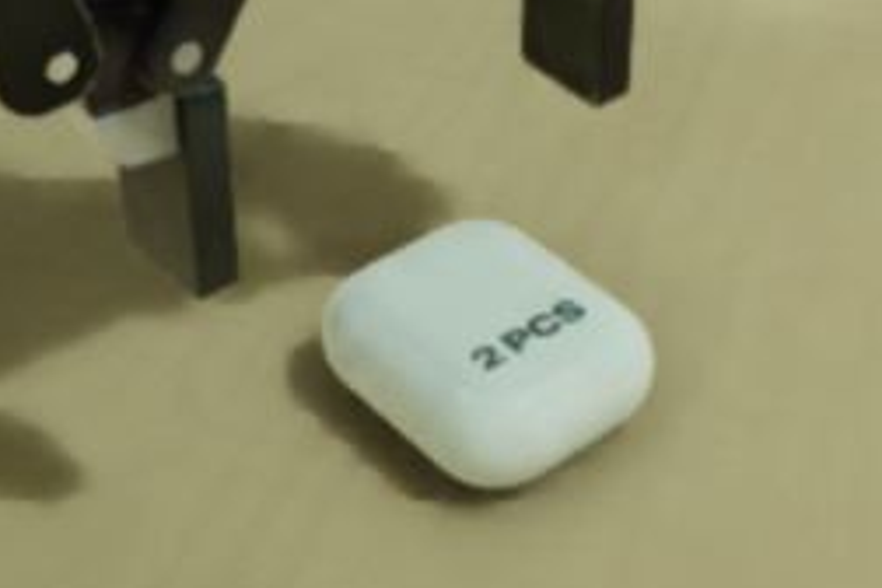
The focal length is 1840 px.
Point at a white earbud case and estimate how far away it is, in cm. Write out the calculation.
Location: (418, 337)
Endpoints: (408, 437), (562, 262)
Apparent size = sqrt((562 - 408)^2 + (437 - 262)^2) = 233 px
Real size ≈ 4.2 cm
Depth = focal length * real size / apparent size = 1840 * 4.2 / 233 = 33.2 cm
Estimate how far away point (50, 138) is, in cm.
39.1
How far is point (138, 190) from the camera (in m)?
0.274
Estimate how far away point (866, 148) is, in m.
0.392
